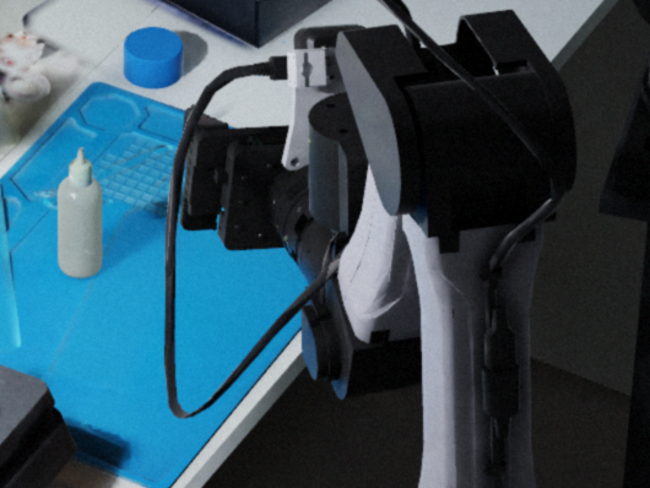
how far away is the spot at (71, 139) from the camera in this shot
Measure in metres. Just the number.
3.02

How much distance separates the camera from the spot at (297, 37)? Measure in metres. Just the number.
2.74

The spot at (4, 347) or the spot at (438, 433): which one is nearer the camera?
spot at (438, 433)

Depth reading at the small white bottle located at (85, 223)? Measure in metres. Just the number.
2.88

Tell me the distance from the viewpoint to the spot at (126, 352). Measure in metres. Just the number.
2.86

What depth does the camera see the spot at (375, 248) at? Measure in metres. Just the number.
2.55

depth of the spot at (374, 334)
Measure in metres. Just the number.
2.58

